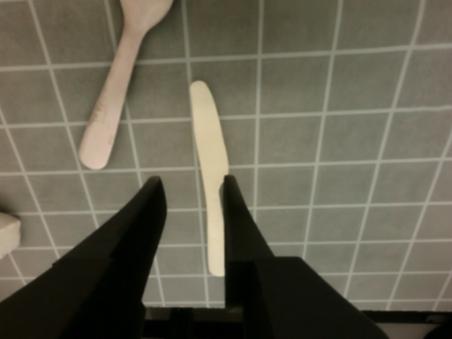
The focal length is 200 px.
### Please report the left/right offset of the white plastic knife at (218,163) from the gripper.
Best guess: 0.4 inches right.

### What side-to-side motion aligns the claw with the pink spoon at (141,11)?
From here, 1.4 inches left.

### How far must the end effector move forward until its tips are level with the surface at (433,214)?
I'd say 1.5 inches.

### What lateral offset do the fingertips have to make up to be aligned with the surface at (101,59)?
About 2.7 inches left.

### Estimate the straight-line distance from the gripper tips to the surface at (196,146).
My estimate: 2.4 inches.

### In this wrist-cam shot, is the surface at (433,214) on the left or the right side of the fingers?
I'm going with right.

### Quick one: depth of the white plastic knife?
The white plastic knife sits about 6.0 inches away.

